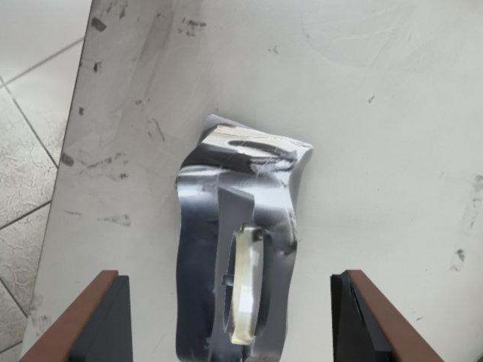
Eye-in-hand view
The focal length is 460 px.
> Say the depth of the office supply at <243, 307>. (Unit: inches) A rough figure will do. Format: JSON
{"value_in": 12}
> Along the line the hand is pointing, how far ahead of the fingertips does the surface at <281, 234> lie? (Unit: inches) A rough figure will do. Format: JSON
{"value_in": 8}
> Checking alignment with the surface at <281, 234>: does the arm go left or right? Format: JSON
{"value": "right"}
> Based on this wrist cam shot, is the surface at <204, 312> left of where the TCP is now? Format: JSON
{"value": true}
